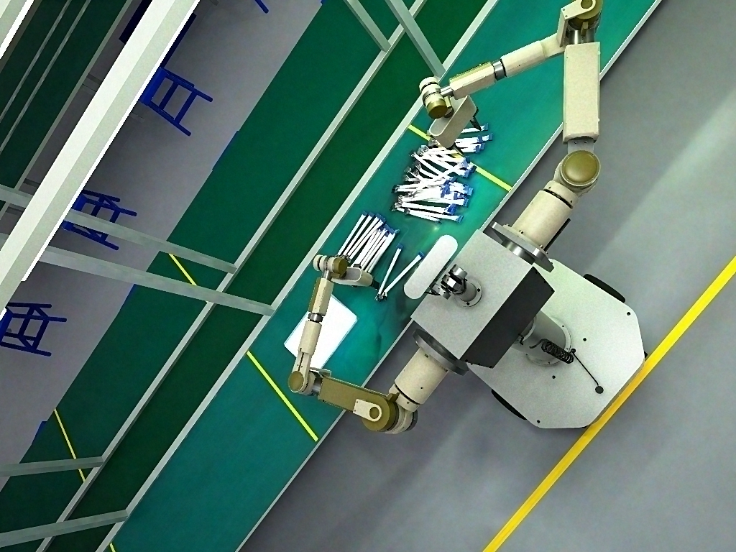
Q1. Which one is closer to the lens, pixel x=98, y=380 or the white cable seen at x=435, y=192, in this image?
A1. the white cable seen at x=435, y=192

Q2. Which one is closer to the lens, pixel x=435, y=196 or pixel x=668, y=144, in this image?
A2. pixel x=435, y=196

Q3. Which one is closer to the lens, pixel x=404, y=158 or pixel x=448, y=473, in this image?
A3. pixel x=404, y=158

Q4. What's the distance from my viewpoint to pixel x=151, y=502 in m?
A4. approximately 2.28 m

Q5. In this picture, how far from the camera is pixel x=722, y=256 in m?
A5. approximately 2.00 m

Q6. What is the direct line distance between pixel x=722, y=256 and the white cable seen at x=435, y=192 in m?
A6. approximately 1.24 m

